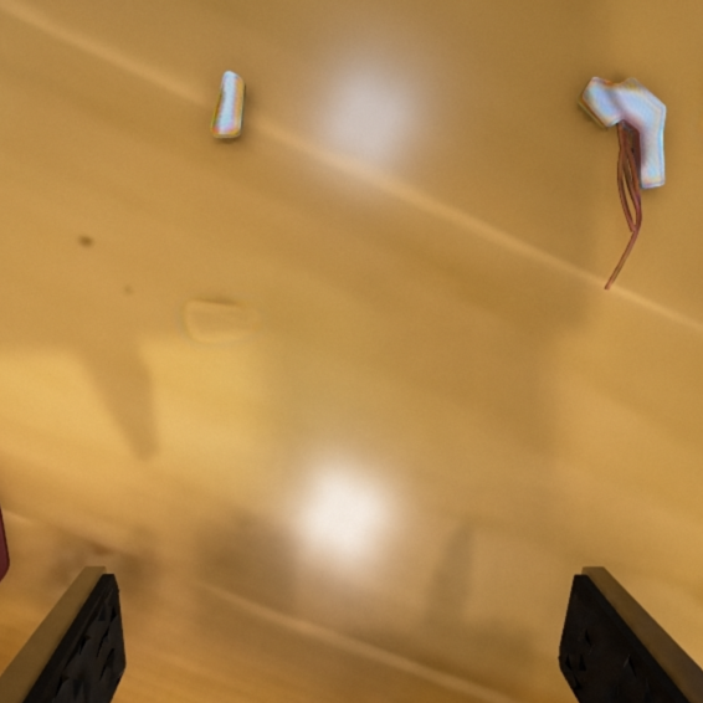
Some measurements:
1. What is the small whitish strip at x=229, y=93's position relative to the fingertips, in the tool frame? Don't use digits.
three centimetres left, ten centimetres up, six centimetres forward
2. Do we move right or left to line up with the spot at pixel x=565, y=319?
right
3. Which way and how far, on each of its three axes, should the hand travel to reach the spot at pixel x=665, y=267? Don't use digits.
nine centimetres right, six centimetres up, six centimetres forward
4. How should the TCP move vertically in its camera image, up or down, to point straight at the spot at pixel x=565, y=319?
up
